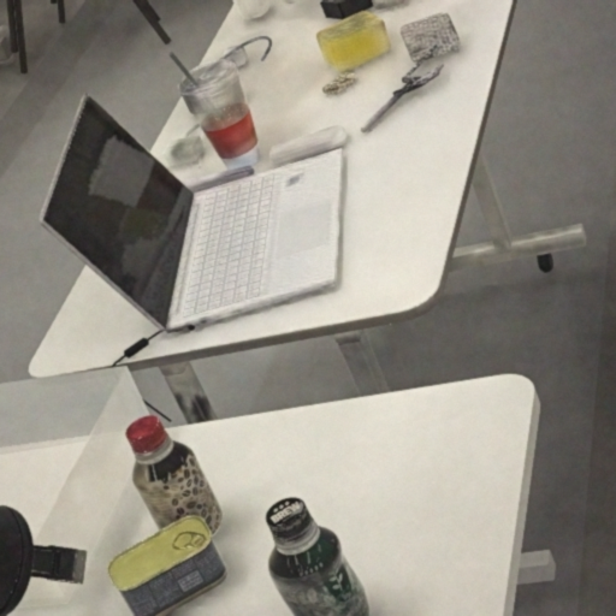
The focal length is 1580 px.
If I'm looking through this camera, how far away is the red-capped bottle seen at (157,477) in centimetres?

149 centimeters.

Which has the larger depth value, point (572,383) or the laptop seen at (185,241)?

Point (572,383).

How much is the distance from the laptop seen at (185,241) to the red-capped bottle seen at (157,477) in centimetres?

84 centimeters.

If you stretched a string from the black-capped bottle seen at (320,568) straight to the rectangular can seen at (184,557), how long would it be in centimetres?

19 centimeters.

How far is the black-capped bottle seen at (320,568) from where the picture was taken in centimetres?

131 centimeters.

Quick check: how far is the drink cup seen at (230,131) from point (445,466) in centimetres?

102 centimeters.

